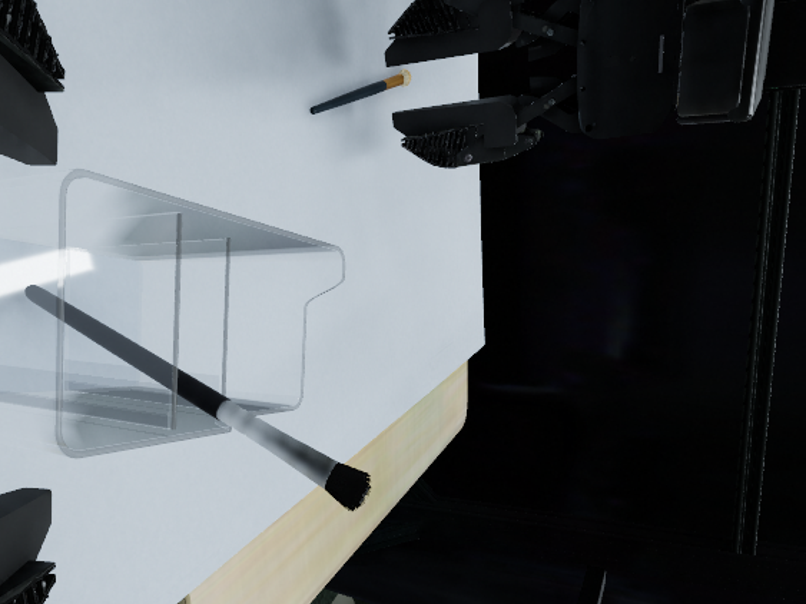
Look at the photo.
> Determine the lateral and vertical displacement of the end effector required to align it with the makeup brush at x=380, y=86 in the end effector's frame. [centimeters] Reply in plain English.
Aligning the claw with the makeup brush at x=380, y=86 in the end effector's frame takes 7.2 centimeters right and 18.2 centimeters up.
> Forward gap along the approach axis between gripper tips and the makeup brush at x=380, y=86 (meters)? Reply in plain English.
To be level with the makeup brush at x=380, y=86, the gripper must still advance 0.305 meters.
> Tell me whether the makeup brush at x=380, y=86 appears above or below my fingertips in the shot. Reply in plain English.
In the shot, the makeup brush at x=380, y=86 is above the fingertips.
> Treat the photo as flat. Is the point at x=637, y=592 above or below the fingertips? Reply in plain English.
In the photo, the point at x=637, y=592 is below the fingertips.
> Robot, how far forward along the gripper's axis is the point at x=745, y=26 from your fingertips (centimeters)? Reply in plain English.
Along the gripper's pointing direction, the point at x=745, y=26 lies ahead of the fingertips by 9.3 centimeters.
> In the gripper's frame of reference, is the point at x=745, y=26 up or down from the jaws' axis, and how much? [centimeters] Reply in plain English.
The TCP, moving up or down in gripper coordinates to center on the point at x=745, y=26, needs to go 11.7 centimeters up.
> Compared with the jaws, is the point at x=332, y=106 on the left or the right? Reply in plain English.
To grasp the point at x=332, y=106, the jaws have to slide right.
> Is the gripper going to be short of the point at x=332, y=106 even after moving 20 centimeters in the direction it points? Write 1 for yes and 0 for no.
1
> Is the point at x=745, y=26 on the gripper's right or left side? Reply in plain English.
The side of the gripper that the point at x=745, y=26 is on is the right.
